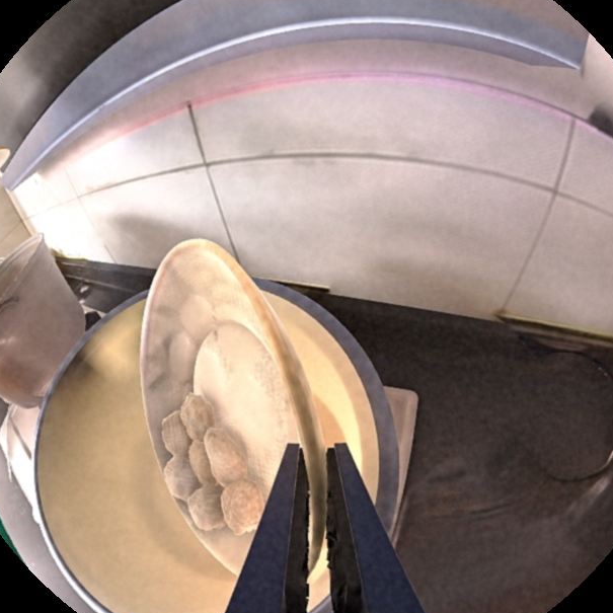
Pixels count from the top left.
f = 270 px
Query: For my depth test, please say which of point [149, 418] and point [53, 370] is the farther object.
Result: Point [53, 370]
Query: please estimate depth for point [405, 475]
A rough figure will do.
Result: 21 centimeters
Query: Determine whether point [306, 392] or point [123, 510] is closer to the camera.
Result: Point [306, 392]
Query: distance from camera to point [238, 310]? A rough figure will do.
Result: 12 centimeters
Query: What's the distance to point [240, 367] from the camera position? A rough figure will do.
Result: 12 centimeters
Query: What is the Euclidean distance between point [306, 392] and point [405, 475]? A rough figure will do.
Result: 22 centimeters
